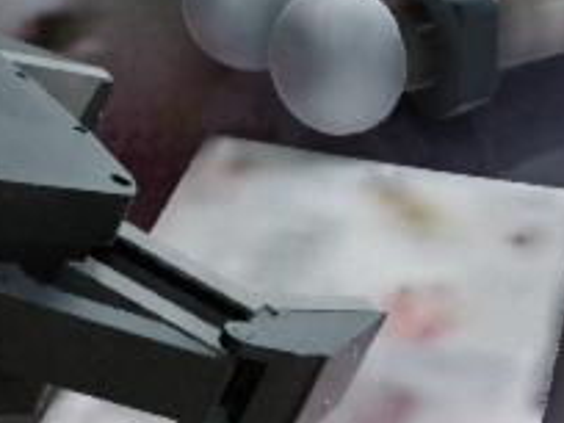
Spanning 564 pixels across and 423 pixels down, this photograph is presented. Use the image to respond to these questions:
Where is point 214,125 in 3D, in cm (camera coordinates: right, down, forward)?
(-2.6, -3.4, 58.3)

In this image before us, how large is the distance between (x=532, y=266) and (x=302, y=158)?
0.103m

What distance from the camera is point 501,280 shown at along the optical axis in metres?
0.506

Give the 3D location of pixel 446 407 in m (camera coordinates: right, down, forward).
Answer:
(0.053, 0.063, 0.468)

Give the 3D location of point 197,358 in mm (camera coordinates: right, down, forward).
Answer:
(-16, 28, 286)

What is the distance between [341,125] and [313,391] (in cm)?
25.1

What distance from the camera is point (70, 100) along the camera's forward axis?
0.396 metres

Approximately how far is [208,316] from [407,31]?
263 millimetres

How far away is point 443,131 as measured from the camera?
57.2 centimetres

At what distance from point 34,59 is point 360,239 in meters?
0.174

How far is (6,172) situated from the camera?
0.901 feet

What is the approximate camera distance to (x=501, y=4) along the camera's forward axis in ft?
1.826

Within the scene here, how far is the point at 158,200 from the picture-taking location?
554 millimetres

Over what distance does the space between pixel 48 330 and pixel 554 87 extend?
0.352 metres

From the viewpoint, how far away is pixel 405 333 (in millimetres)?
492

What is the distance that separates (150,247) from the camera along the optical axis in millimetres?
307

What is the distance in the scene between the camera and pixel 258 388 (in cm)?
29.4
